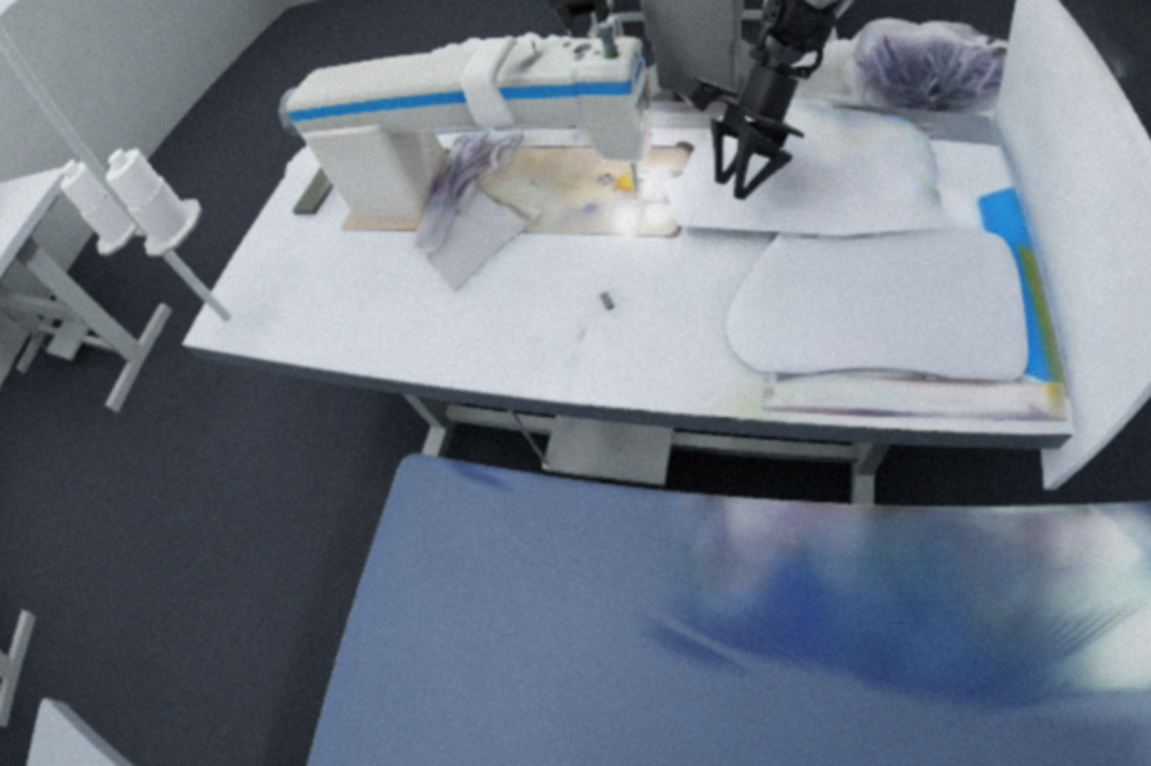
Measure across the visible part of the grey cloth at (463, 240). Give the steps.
Physical size ≈ 13.5 cm
Opposite edges: (434, 267), (506, 203)
Apparent size = √((506 - 434)² + (267 - 203)²) = 96 px
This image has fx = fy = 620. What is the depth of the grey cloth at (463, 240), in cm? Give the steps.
Depth = focal length · physical size / apparent size = 620 · 13.5 / 96 = 87.2 cm
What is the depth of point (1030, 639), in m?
0.431
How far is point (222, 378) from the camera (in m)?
1.749
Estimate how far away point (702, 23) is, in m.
1.100
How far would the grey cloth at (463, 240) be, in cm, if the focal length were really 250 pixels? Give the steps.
Depth = focal length · physical size / apparent size = 250 · 13.5 / 96 = 35.2 cm
